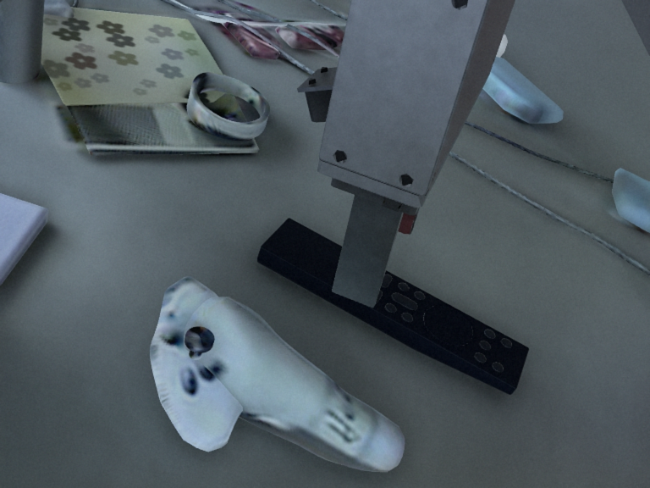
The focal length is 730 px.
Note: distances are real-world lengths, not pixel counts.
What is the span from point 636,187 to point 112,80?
1.457 ft

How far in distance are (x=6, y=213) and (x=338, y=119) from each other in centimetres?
22.6

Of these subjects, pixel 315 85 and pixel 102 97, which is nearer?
pixel 315 85

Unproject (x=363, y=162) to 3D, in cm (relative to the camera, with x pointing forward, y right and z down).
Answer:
(27.4, 1.4, -3.1)

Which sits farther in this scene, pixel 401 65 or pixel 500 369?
pixel 500 369

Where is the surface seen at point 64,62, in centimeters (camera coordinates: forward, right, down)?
(53.6, -19.1, -13.4)

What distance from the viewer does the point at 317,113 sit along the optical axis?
0.34 metres

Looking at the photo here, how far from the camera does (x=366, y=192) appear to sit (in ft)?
0.98

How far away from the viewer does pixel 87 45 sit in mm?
563

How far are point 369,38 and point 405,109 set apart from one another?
0.03 m

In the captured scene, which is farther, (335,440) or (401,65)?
(335,440)

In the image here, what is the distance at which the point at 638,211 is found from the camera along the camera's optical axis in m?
0.61

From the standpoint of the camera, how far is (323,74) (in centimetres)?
34.8

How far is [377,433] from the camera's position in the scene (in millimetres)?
341

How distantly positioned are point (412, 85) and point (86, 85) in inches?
13.48

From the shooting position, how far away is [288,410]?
0.33m

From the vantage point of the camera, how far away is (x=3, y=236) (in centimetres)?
38.8
